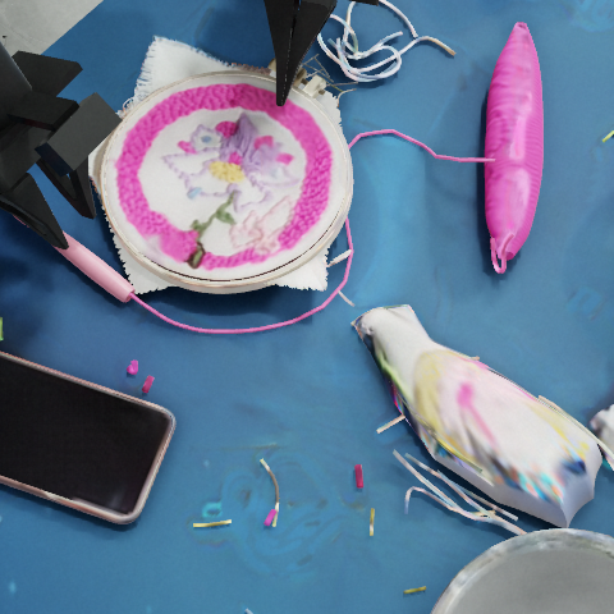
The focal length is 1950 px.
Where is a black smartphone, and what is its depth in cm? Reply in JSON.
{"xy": [105, 452], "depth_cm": 118.3}
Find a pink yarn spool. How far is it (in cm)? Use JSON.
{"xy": [521, 95], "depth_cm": 126.3}
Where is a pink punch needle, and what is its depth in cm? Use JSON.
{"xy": [110, 282], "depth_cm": 122.7}
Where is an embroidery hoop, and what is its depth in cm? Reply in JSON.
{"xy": [201, 142], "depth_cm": 126.8}
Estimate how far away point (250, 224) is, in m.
1.232
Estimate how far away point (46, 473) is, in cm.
117.6
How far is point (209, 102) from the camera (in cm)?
127.9
